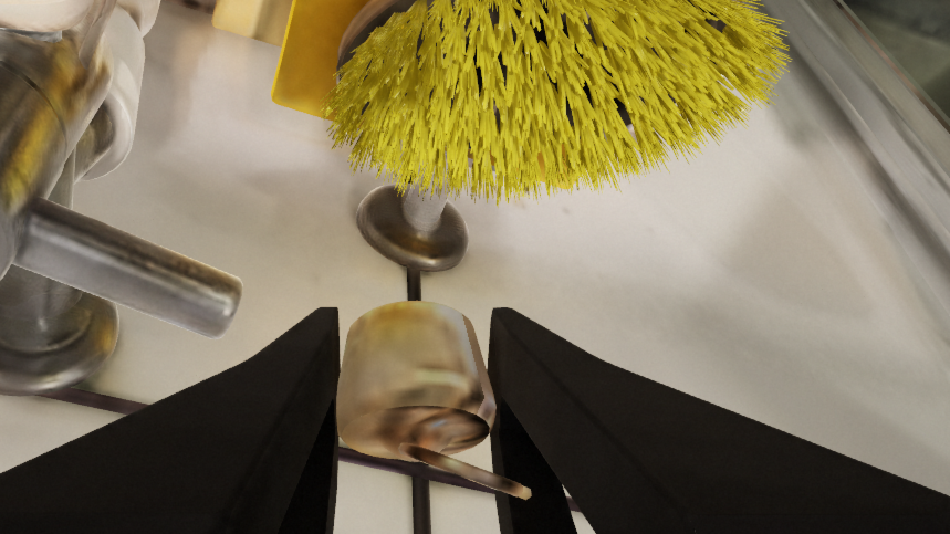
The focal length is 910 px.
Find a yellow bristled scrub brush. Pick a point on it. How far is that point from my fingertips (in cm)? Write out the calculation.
Where the fingertips would meet: at (414, 345), depth ≈ 13.3 cm
Yellow bristled scrub brush: at (472, 44), depth ≈ 25.3 cm
Forward = object depth - fingertip depth = 25.3 - 13.3 = 12.0 cm
Right of the fingertips ≈ 2.0 cm
Down from the fingertips ≈ -7.9 cm
Straight-line distance = √(forward² + right² + down²) = √(12.0² + 2.0² + (-7.9)²) = 14.5 cm
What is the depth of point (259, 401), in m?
0.080
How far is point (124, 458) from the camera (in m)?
0.065
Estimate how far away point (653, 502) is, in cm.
6.1
